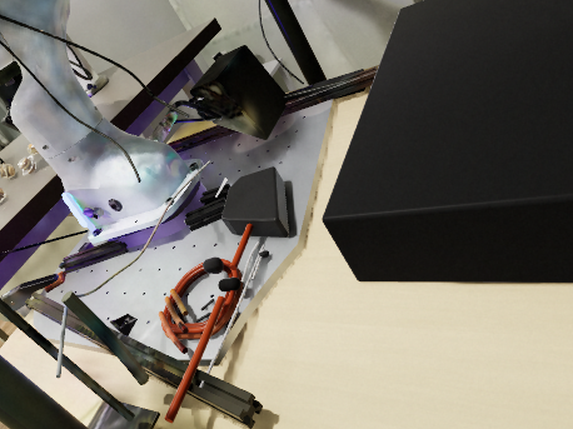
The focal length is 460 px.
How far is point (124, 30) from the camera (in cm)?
185.0
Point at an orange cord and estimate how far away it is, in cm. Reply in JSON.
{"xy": [222, 315], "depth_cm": 46.9}
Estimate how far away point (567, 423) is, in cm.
27.6
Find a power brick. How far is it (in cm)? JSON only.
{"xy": [249, 201], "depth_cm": 57.8}
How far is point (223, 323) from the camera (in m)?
0.468
